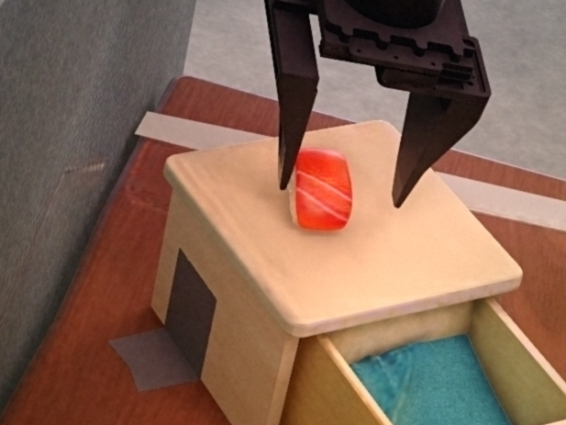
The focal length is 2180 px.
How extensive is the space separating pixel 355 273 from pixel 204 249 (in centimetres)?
8.9

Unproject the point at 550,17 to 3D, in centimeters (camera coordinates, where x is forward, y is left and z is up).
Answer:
(293.6, -36.0, 26.2)

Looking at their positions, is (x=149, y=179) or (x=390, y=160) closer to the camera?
(x=390, y=160)

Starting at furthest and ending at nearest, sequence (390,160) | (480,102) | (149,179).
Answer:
(149,179) > (390,160) > (480,102)

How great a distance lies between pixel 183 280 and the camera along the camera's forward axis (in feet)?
3.924

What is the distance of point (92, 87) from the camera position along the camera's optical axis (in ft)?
3.966

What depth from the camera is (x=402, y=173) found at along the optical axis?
3.827 feet

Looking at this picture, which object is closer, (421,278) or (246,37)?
(421,278)

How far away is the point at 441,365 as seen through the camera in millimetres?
1162

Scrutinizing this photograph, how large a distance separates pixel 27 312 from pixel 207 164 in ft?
0.428

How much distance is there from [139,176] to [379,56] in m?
0.281

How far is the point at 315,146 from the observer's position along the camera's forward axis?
1218mm

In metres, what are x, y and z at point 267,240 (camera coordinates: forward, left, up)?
(1.141, 0.008, -0.014)

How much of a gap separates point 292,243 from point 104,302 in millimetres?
146

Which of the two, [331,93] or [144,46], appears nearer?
[144,46]

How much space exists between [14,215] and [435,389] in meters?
0.241

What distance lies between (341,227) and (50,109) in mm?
165

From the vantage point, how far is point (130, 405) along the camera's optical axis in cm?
117.2

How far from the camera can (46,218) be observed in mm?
1182

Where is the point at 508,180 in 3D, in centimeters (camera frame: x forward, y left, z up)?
(141.0, -14.6, 2.1)

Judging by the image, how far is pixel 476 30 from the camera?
2873 millimetres

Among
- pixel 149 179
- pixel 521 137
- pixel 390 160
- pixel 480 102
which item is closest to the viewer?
pixel 480 102

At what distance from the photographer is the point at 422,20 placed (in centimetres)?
111.7
